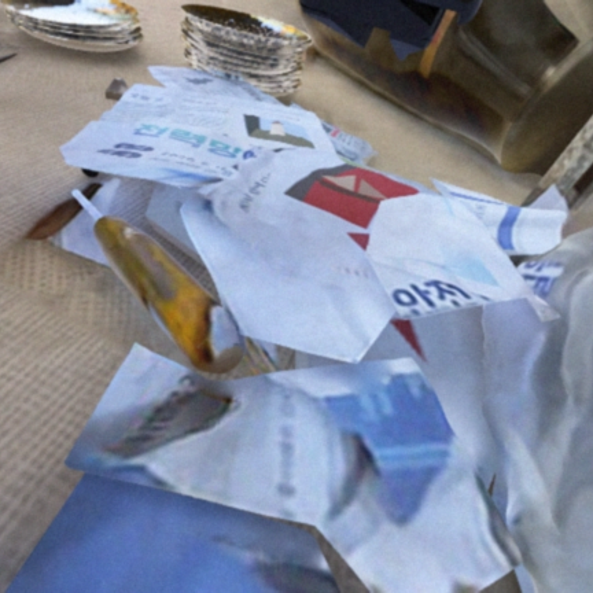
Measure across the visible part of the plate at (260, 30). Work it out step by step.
True size ≈ 18.4 cm
Opposite edges: (182, 11), (305, 42)
Size in the image = sqrt((305 - 182)^2 + (42 - 11)^2) = 127 px
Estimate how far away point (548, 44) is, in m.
0.460
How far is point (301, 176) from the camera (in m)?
0.285
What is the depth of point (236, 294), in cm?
17.0
